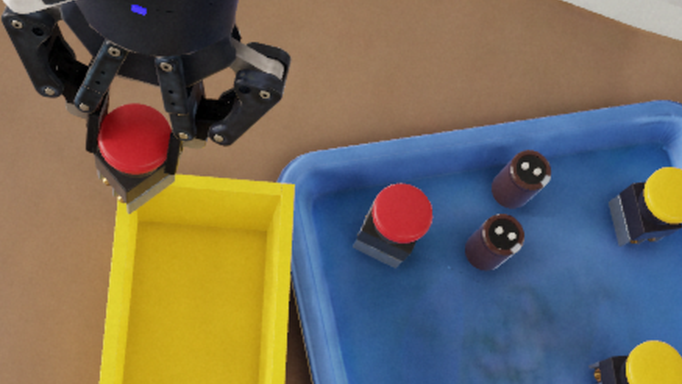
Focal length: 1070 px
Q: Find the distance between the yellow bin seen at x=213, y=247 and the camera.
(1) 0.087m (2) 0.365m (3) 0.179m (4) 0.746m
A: 4
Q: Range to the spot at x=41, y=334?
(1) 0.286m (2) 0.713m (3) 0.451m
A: 2
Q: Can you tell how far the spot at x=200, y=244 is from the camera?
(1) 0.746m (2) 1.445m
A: 1
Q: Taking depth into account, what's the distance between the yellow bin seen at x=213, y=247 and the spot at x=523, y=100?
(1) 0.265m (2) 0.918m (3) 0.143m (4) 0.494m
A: 1
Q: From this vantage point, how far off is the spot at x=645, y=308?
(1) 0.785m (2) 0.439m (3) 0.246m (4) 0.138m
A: 1
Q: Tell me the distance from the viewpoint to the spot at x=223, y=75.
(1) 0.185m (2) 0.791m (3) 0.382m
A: 2
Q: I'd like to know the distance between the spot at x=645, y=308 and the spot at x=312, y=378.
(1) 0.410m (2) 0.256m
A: 2
